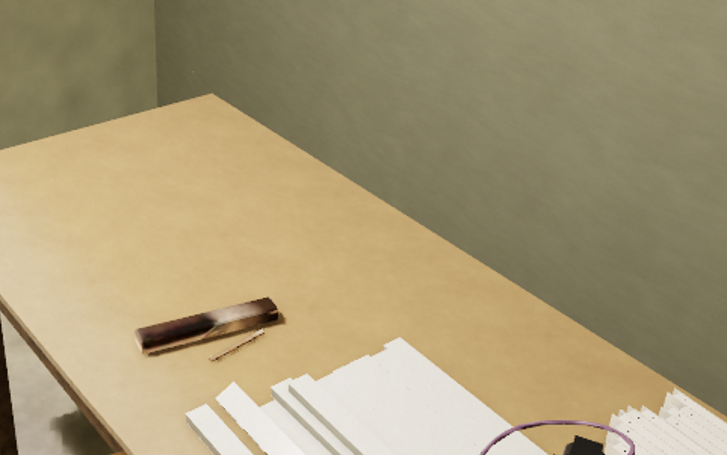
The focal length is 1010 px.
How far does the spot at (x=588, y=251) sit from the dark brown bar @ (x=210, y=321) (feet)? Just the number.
4.2

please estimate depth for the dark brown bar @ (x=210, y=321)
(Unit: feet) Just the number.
6.2

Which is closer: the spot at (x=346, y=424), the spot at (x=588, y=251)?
spot at (x=346, y=424)

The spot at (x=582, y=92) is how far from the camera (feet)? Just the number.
8.7

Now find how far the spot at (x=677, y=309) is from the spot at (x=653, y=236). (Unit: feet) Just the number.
0.6

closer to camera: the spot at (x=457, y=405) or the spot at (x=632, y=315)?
spot at (x=457, y=405)

